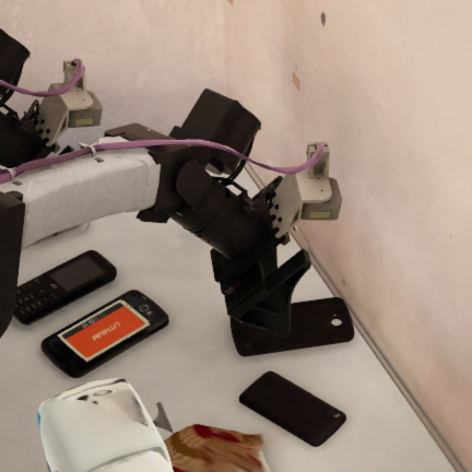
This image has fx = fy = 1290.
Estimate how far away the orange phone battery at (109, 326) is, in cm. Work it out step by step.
Physical size: about 8.7 cm
Edges: (71, 349), (137, 310)
Size in pixels = sqrt((137 - 71)^2 + (349 - 310)^2) = 77 px
Depth = focal length * physical size / size in pixels = 1290 * 8.7 / 77 = 145.8 cm
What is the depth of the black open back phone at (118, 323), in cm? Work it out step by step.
Physical size: about 13.3 cm
Edges: (53, 363), (155, 302)
Size in pixels = sqrt((155 - 53)^2 + (363 - 302)^2) = 119 px
Depth = focal length * physical size / size in pixels = 1290 * 13.3 / 119 = 144.2 cm
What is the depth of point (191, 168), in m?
1.18
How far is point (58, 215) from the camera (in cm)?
106.4
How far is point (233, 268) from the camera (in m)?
1.29
